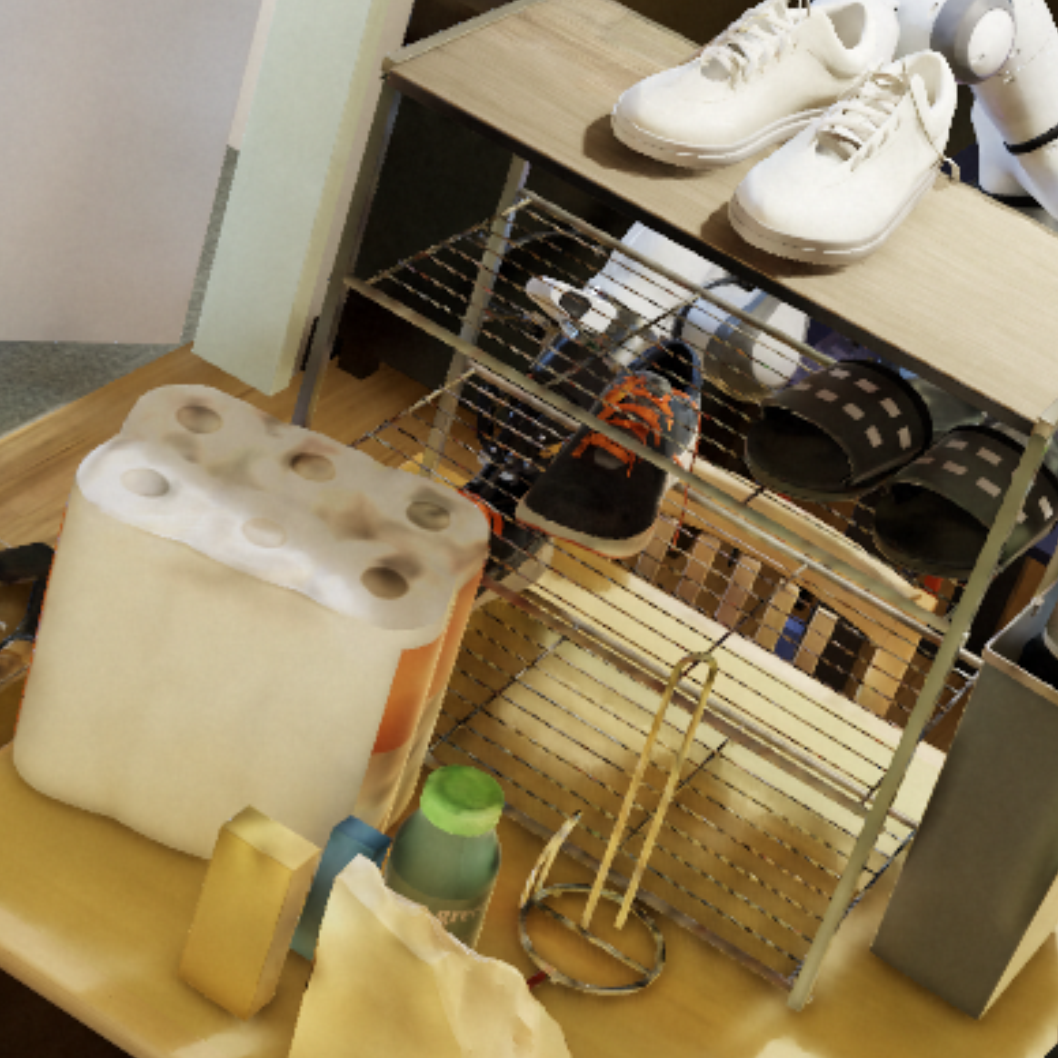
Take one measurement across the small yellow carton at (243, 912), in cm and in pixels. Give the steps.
Real size ≈ 7.8 cm
Edges: (199, 898), (293, 928)
Size in the image = √((293 - 199)² + (928 - 898)²) = 99 px
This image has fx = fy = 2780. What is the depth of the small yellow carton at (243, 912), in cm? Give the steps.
Depth = focal length × real size / size in the image = 2780 × 7.8 / 99 = 219.0 cm
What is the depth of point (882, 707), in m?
2.840
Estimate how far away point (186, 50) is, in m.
4.085
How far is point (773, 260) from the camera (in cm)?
217.1
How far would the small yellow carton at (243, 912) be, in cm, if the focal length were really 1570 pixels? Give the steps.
Depth = focal length × real size / size in the image = 1570 × 7.8 / 99 = 123.7 cm
